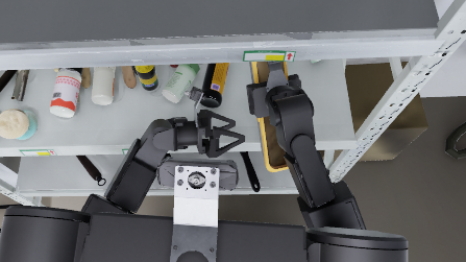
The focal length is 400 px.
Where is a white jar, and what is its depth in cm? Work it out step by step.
Pixel: (63, 108)
Opposite edges: (53, 90), (78, 95)
Size in pixels = √((78 − 53)² + (95 − 90)²) = 25 px
True size ≈ 6.3 cm
Distance = focal length × true size ÷ size in pixels = 400 × 6.3 ÷ 25 = 100.8 cm
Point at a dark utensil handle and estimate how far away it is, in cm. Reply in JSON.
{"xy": [89, 168], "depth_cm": 136.5}
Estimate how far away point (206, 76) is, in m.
1.06
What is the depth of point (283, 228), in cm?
47.4
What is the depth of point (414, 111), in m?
1.51
